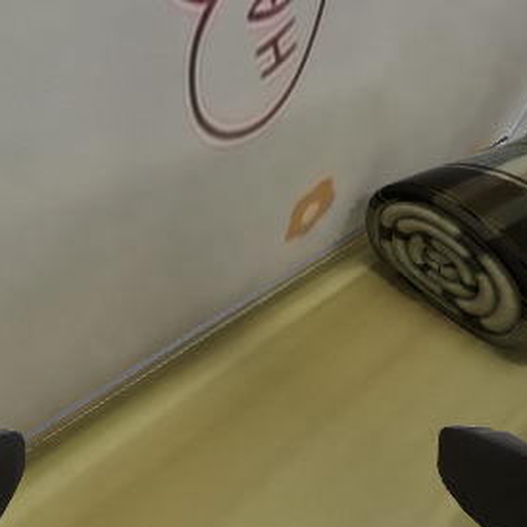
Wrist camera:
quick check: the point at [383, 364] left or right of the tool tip Right.
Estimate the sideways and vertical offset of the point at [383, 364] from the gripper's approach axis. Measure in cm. Right: 9.2 centimeters, down: 5.7 centimeters.
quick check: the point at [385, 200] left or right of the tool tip Right.
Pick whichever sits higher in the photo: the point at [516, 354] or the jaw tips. The point at [516, 354].
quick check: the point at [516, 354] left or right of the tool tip Right.
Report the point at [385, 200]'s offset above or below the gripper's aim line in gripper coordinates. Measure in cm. Up: 3.1 centimeters.
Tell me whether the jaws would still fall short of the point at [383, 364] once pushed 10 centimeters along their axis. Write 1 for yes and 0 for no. 1
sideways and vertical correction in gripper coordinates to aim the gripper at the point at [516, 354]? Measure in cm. Right: 17.3 centimeters, down: 5.5 centimeters.
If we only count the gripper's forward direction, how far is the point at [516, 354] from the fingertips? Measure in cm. 25.1 centimeters.
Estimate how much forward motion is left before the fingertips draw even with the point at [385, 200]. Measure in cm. 29.9 centimeters.
